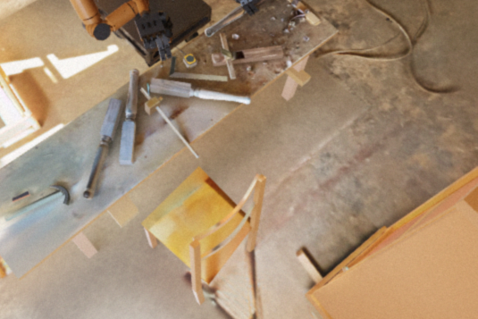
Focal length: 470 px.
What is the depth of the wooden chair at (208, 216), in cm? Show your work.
Real span ≈ 42.5 cm
Opposite edges: (178, 186), (238, 246)
Span in pixels = √((238 − 178)² + (246 − 186)²) = 85 px
Distance = focal length × real span / span in pixels = 470 × 42.5 / 85 = 235.0 cm
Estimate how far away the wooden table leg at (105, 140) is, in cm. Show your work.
Real span ≈ 51.8 cm
Opposite edges: (87, 199), (118, 99)
Span in pixels = √((118 − 87)² + (199 − 99)²) = 105 px
Distance = focal length × real span / span in pixels = 470 × 51.8 / 105 = 231.9 cm
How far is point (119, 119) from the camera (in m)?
2.357
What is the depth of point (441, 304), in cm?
146.8
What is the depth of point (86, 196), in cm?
212.5
